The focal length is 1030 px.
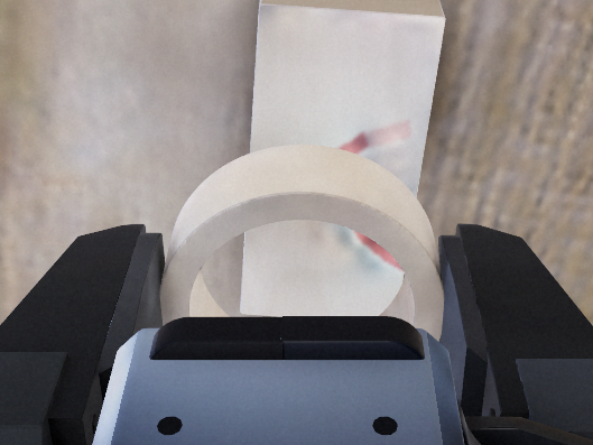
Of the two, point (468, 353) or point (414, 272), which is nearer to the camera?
point (468, 353)

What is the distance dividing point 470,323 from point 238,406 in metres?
0.056

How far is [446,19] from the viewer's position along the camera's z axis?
0.175 m

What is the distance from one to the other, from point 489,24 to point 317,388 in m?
0.111

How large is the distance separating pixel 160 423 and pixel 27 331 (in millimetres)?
54

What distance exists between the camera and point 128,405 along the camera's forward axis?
78 mm

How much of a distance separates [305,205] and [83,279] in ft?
0.102

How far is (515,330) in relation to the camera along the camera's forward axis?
0.125 metres

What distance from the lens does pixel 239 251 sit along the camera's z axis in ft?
0.656

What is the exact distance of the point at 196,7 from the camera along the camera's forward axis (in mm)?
174

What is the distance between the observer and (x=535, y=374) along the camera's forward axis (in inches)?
4.55

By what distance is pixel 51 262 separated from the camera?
202 mm

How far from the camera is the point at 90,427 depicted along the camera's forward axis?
4.51 inches

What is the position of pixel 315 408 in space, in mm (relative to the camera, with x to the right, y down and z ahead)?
(1, 14, 77)

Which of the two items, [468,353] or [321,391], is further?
[468,353]

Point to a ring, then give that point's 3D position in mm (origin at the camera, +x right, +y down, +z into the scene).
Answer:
(315, 192), at (3, -4, 138)

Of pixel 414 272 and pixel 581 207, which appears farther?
pixel 581 207

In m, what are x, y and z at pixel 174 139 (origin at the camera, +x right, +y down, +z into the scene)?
(-0.022, -0.015, 0.187)
